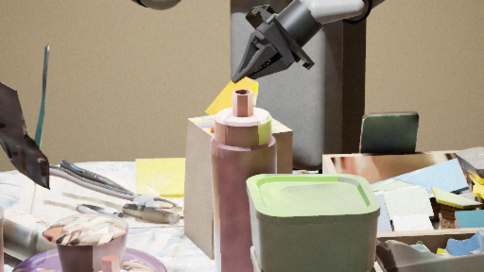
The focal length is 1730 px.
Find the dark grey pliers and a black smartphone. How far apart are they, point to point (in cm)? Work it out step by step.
Dark grey pliers: at (109, 187), depth: about 235.6 cm
Black smartphone: at (395, 130), depth: about 233.5 cm
Gap across the image: about 39.7 cm
Depth gap = 235.6 - 233.5 = 2.1 cm
Straight-line distance = sqrt(gap across the image^2 + depth gap^2) = sqrt(39.7^2 + 2.1^2) = 39.8 cm
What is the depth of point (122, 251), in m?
1.972
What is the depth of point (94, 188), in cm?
235.9
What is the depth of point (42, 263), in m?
2.035
